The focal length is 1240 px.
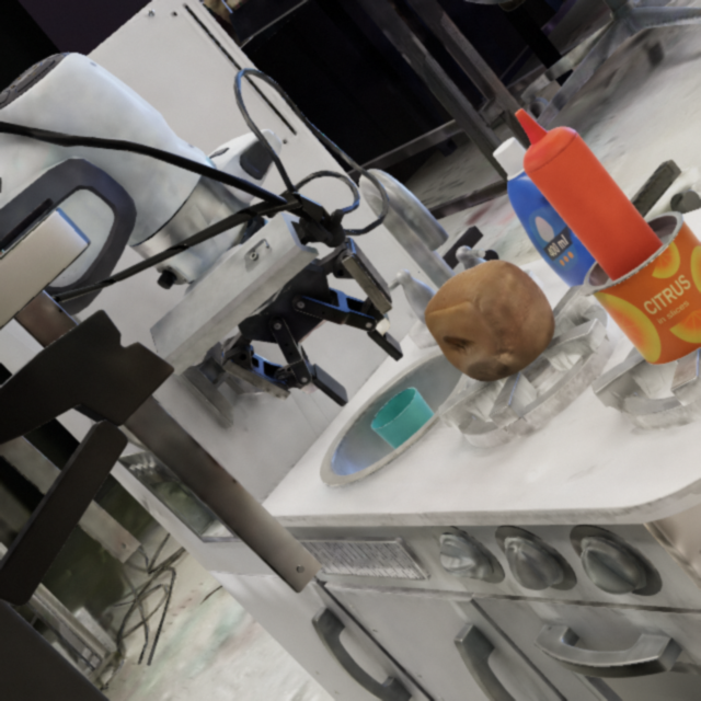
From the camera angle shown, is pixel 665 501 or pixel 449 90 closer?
pixel 665 501

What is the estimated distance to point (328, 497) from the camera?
983mm

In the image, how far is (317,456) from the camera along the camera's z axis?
1.086 m

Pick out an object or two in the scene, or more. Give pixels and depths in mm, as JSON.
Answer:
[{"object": "stove knob", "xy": [610, 570], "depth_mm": 706}, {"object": "brown bread loaf", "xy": [513, 315], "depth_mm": 812}]

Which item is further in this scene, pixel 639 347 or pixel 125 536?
pixel 125 536

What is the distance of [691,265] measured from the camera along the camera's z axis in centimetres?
66.5

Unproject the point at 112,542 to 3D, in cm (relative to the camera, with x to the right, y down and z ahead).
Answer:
(-15.7, 12.7, 81.9)

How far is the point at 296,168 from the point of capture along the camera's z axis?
1.148 metres

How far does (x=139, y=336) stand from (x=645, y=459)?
51.4cm

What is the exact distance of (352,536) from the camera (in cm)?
96.9

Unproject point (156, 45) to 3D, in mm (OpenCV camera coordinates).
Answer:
(-172, -270, 1097)

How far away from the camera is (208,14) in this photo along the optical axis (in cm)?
112.5

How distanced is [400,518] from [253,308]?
0.585ft

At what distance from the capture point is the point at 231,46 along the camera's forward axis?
3.715 ft

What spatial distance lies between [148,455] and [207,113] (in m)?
0.317

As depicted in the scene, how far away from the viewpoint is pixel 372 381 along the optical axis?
3.745 feet

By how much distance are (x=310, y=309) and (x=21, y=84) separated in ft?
0.875

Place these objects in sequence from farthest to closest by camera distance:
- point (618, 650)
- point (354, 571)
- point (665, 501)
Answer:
point (354, 571)
point (618, 650)
point (665, 501)
